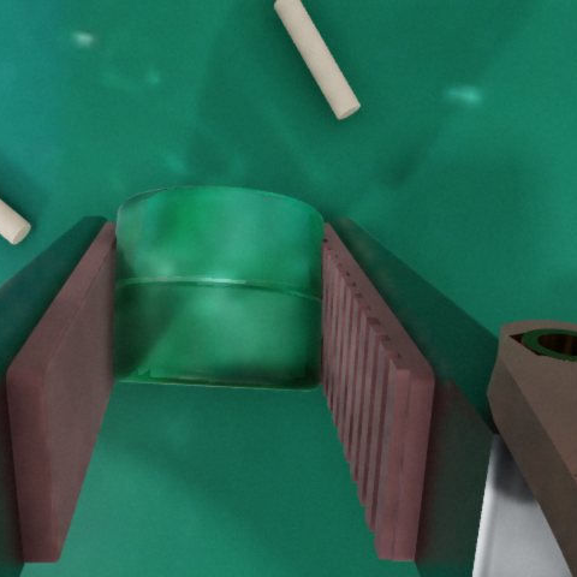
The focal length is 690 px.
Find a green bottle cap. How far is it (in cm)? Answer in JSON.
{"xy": [201, 281], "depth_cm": 8.9}
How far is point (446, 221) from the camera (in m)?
0.139
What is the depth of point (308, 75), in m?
0.141
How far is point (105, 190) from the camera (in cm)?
13.8
